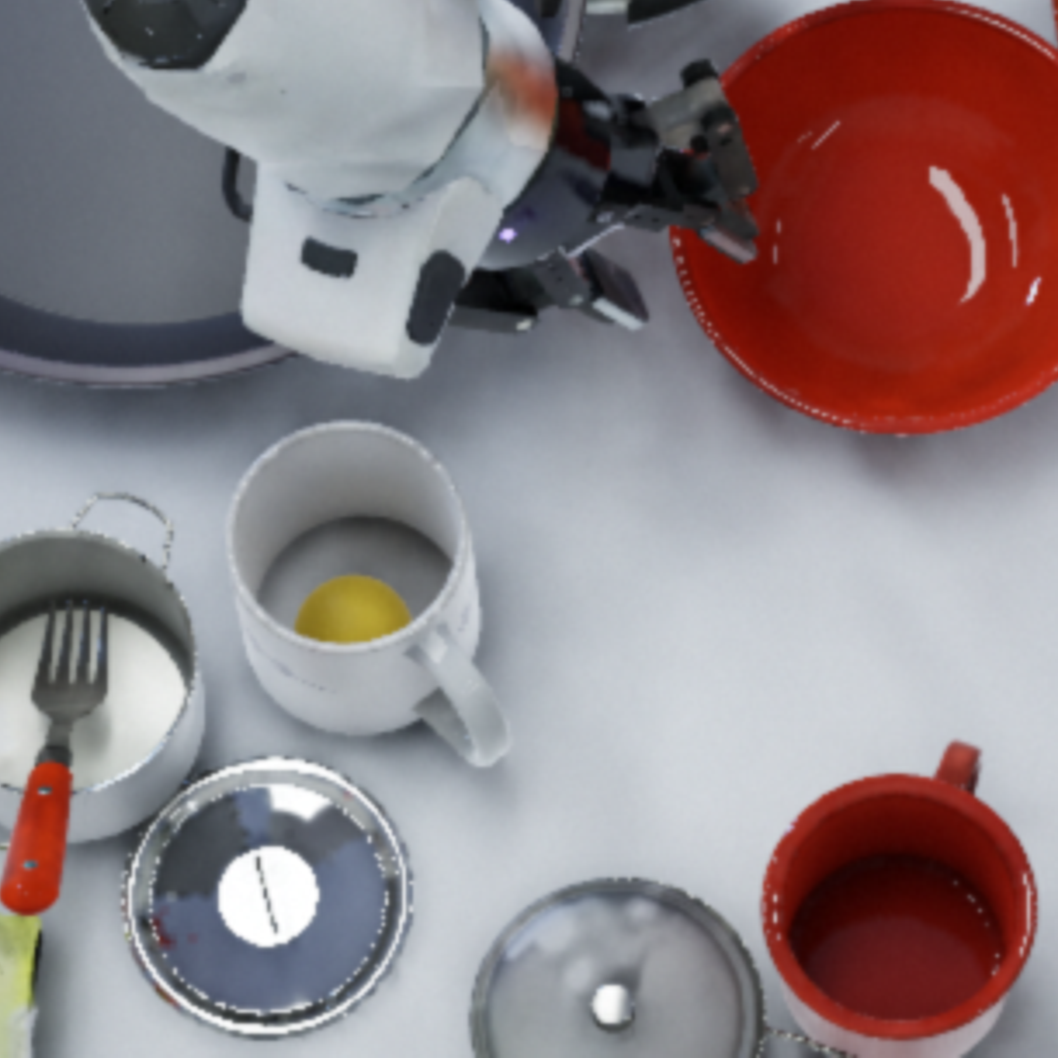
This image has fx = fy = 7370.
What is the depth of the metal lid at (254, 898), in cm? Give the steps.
Physical span ~ 10.0 cm
Opposite edges: (122, 898), (415, 898)
Span in the image = 415 - 122 = 293 px
Distance from the camera = focal length * physical span / span in the image = 7370 * 10.0 / 293 = 251.5 cm
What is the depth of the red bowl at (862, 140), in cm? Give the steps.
Physical span ~ 16.1 cm
Opposite edges: (842, 425), (979, 7)
Span in the image = sqrt((979 - 842)**2 + (425 - 7)**2) = 440 px
Distance from the camera = focal length * physical span / span in the image = 7370 * 16.1 / 440 = 269.7 cm
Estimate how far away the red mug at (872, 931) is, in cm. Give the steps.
Physical span ~ 9.1 cm
Opposite edges: (777, 970), (1031, 867)
Span in the image = sqrt((1031 - 777)**2 + (970 - 867)**2) = 274 px
Distance from the camera = focal length * physical span / span in the image = 7370 * 9.1 / 274 = 244.8 cm
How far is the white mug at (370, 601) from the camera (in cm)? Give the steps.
Physical span ~ 7.9 cm
Opposite edges: (243, 626), (474, 581)
Span in the image = sqrt((474 - 243)**2 + (626 - 581)**2) = 235 px
Distance from the camera = focal length * physical span / span in the image = 7370 * 7.9 / 235 = 247.8 cm
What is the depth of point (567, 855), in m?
2.523
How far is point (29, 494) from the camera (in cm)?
256.5
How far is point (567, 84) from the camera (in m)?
2.387
